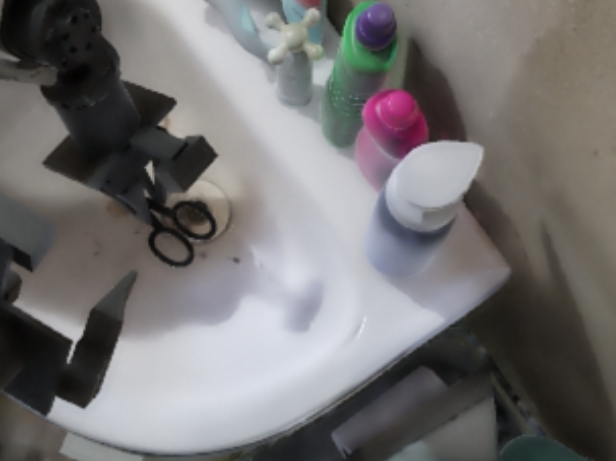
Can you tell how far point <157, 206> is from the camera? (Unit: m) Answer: 1.21 m
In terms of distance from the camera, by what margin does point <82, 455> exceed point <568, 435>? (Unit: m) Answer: 0.65 m
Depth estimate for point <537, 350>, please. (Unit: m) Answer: 1.21 m
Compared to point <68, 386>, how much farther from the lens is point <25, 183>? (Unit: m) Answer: 0.45 m
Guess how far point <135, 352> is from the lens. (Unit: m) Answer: 1.22 m
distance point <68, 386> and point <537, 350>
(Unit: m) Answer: 0.52 m
